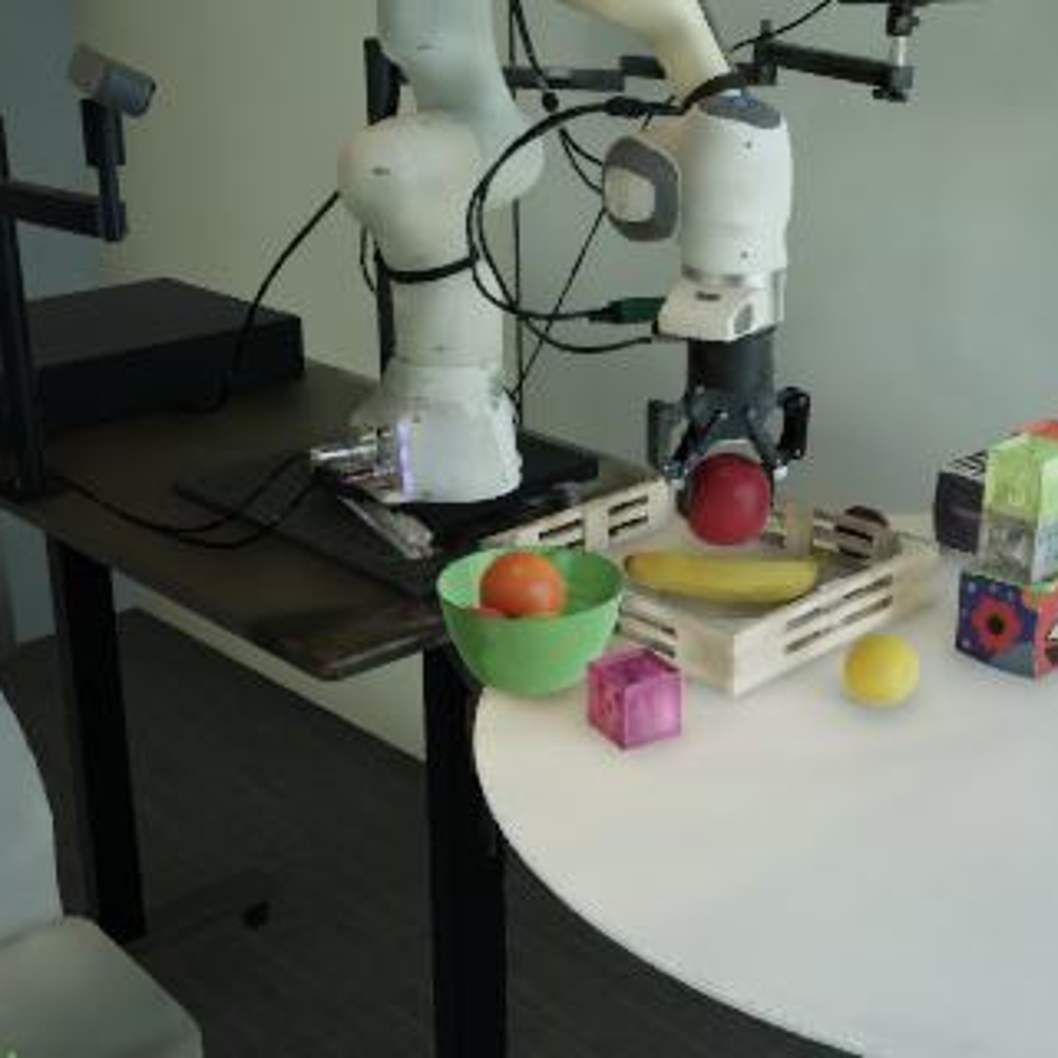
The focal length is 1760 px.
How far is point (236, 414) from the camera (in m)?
2.286
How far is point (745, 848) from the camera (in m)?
1.202
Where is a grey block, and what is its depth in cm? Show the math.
Position in the image: (1016, 553)
Opposite edges: (1024, 522), (1024, 585)
Size in pixels = 585 - 522 = 63 px
Physical size: about 5.2 cm
Distance from the camera = focal length * physical size / size in pixels = 1760 * 5.2 / 63 = 145.3 cm
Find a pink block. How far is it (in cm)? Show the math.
Position in the image: (636, 682)
Opposite edges: (634, 648), (634, 746)
Size in pixels = 746 - 648 = 98 px
Physical size: about 8.0 cm
Distance from the camera = focal length * physical size / size in pixels = 1760 * 8.0 / 98 = 143.7 cm
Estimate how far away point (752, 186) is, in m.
1.405
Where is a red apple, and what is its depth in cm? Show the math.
Position in the image: (742, 517)
Opposite edges: (727, 453), (727, 545)
Size in pixels = 545 - 453 = 92 px
Physical size: about 8.0 cm
Distance from the camera = focal length * physical size / size in pixels = 1760 * 8.0 / 92 = 153.0 cm
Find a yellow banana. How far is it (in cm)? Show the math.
Position in the image: (775, 573)
Opposite edges: (632, 576), (816, 576)
Size in pixels = 816 - 632 = 184 px
Physical size: about 16.6 cm
Distance from the camera = focal length * physical size / size in pixels = 1760 * 16.6 / 184 = 158.8 cm
